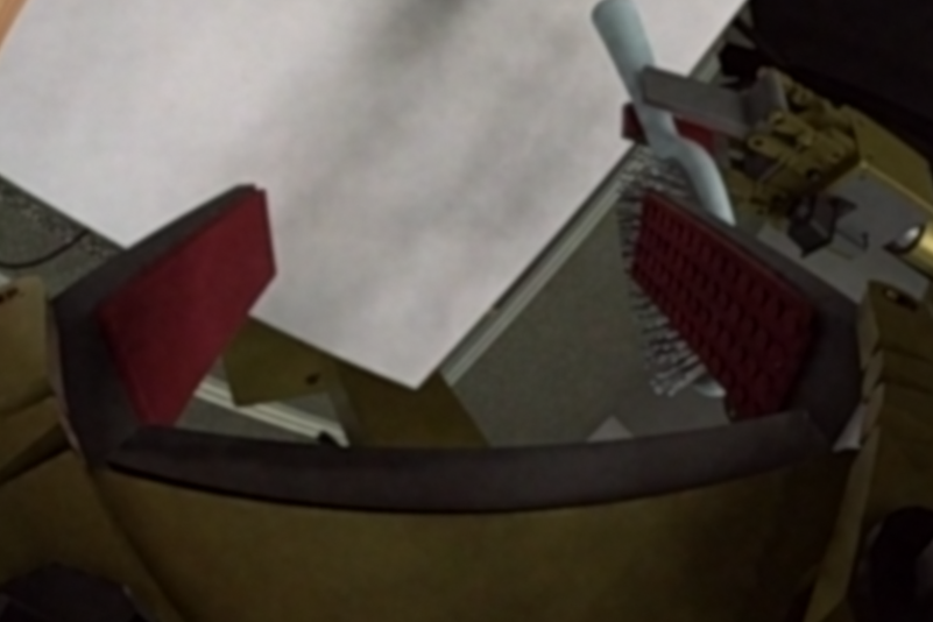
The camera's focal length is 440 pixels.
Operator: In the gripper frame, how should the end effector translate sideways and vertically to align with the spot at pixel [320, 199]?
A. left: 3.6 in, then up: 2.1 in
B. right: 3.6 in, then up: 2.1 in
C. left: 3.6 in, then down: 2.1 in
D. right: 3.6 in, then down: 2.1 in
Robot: C. left: 3.6 in, then down: 2.1 in
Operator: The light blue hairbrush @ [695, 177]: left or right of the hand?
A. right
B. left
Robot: A. right
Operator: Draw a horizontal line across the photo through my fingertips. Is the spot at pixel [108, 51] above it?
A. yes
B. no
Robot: A. yes
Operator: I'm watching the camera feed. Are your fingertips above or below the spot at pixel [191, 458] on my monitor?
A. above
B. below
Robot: A. above
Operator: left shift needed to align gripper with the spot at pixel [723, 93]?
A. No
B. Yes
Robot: A. No
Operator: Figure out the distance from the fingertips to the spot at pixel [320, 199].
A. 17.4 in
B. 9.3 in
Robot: B. 9.3 in
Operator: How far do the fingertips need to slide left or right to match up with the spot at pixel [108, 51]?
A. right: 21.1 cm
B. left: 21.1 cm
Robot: B. left: 21.1 cm
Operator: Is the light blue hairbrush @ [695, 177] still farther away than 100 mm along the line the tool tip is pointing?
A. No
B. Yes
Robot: A. No
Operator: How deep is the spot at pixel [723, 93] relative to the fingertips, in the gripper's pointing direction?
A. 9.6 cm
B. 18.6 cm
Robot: A. 9.6 cm
